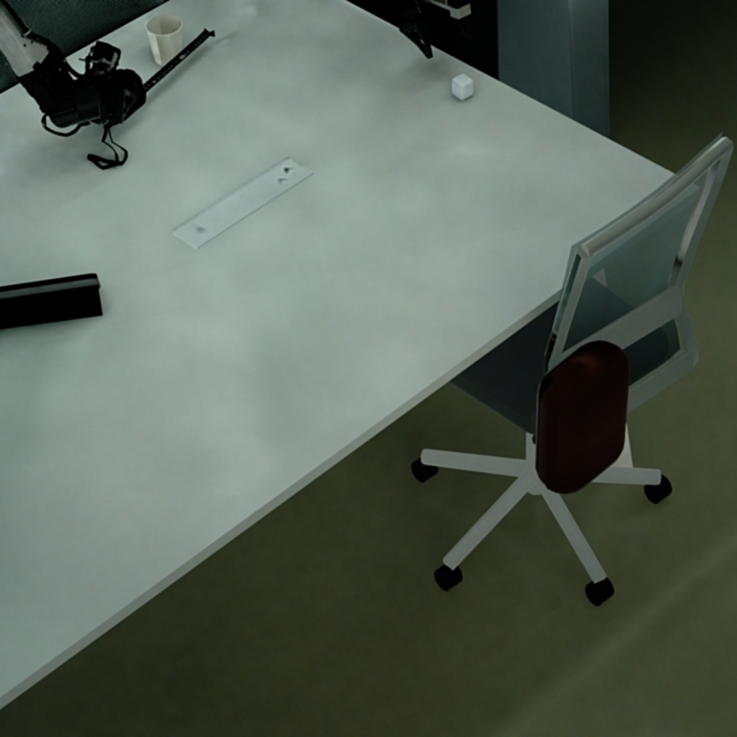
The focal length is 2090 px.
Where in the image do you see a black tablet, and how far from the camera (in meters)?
(59, 296), 3.598 meters

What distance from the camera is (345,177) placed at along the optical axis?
3866 mm

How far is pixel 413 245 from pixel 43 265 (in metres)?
0.660

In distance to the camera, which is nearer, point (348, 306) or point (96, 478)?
point (96, 478)

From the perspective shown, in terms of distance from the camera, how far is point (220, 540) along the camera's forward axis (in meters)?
3.241

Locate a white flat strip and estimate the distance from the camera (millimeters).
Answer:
[227,212], 3802 millimeters

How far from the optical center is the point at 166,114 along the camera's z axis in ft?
13.213

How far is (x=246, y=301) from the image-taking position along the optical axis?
142.79 inches

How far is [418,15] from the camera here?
13.084 ft

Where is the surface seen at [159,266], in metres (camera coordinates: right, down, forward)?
(-0.371, -0.181, 3.704)

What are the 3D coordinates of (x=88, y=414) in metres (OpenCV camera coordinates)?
(-0.461, 0.075, 3.441)

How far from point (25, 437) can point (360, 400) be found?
0.551 m

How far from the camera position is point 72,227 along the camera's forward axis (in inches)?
149.28

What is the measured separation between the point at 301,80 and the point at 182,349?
30.84 inches

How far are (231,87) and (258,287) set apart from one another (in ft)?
1.960

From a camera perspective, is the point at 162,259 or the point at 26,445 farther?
the point at 162,259

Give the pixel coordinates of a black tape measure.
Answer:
(130,83)

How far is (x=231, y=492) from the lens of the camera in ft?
10.834

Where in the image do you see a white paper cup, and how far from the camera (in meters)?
[163,27], 4.147 meters

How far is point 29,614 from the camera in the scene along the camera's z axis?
123.51 inches

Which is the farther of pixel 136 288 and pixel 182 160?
pixel 182 160
